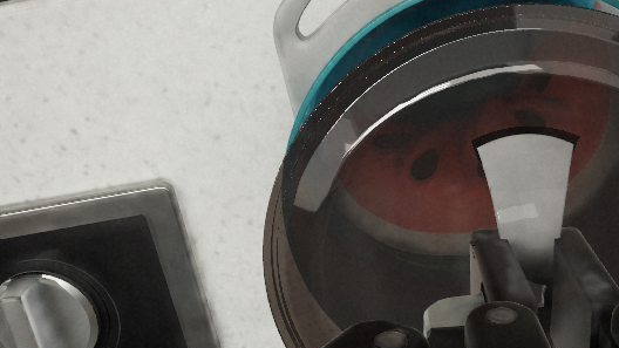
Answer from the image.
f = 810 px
wrist view, how much up or down to line the jaws with the stove knob?
63 millimeters down in the wrist view.

Find the distance between the stove knob and the camera.
The camera is 295 millimeters from the stove knob.

How far left or right of the fingertips is the stove knob?
152 millimeters left, more or less.

